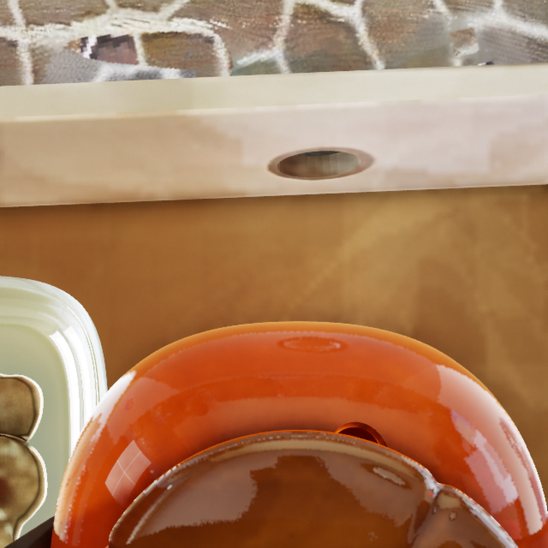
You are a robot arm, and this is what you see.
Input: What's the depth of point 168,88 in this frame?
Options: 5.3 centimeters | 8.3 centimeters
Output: 8.3 centimeters
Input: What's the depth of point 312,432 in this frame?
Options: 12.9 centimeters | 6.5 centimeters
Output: 6.5 centimeters
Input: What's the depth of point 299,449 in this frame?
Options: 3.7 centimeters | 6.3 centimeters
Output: 6.3 centimeters
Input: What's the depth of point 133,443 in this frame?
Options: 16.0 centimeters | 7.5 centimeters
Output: 7.5 centimeters
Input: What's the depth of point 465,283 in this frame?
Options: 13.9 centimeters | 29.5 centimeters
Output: 13.9 centimeters
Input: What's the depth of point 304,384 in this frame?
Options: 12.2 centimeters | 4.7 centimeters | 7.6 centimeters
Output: 7.6 centimeters
